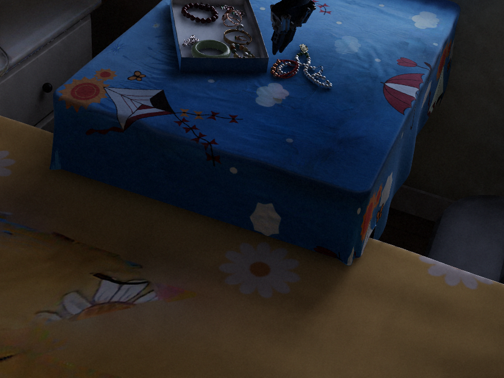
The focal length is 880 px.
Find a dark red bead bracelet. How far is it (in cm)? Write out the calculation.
Location: (207, 8)
Opposite edges: (181, 9), (218, 16)
Size in the image = sqrt((218 - 181)^2 + (16 - 9)^2) = 38 px
Actual size: about 8.5 cm
Depth = focal length * actual size / size in the image = 880 * 8.5 / 38 = 196.8 cm
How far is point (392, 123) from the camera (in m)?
1.645
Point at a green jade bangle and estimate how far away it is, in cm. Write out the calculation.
Location: (217, 44)
Opposite edges: (191, 48), (229, 48)
Size in the image = 229 - 191 = 38 px
Actual size: about 7.8 cm
Depth = focal length * actual size / size in the image = 880 * 7.8 / 38 = 180.6 cm
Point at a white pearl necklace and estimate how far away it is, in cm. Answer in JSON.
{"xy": [303, 48], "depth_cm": 184.9}
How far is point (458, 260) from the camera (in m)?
1.890
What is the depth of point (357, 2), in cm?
207.5
